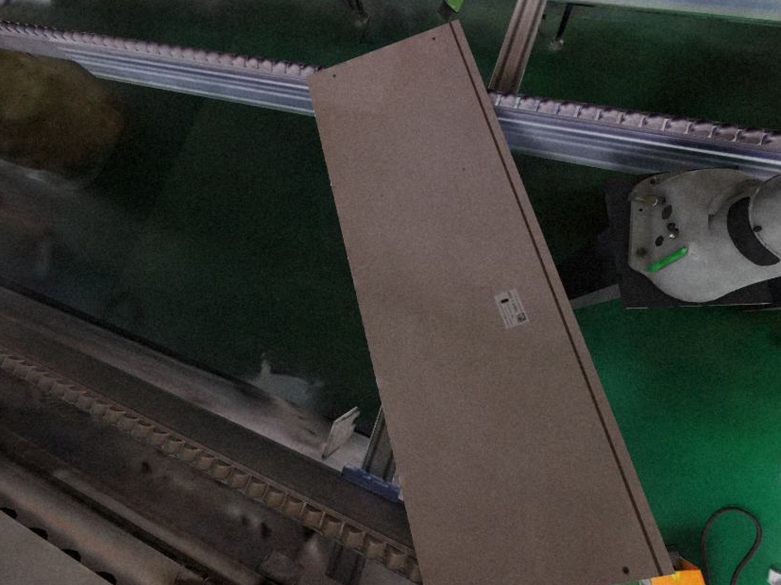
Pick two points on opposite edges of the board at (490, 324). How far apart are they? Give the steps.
Actual size ≈ 35.1 cm
Opposite edges: (373, 370), (566, 295)
Apparent size = √((566 - 373)² + (370 - 295)²) = 207 px
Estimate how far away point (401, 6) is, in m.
1.820
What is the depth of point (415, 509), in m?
0.442
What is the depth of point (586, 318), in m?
1.339
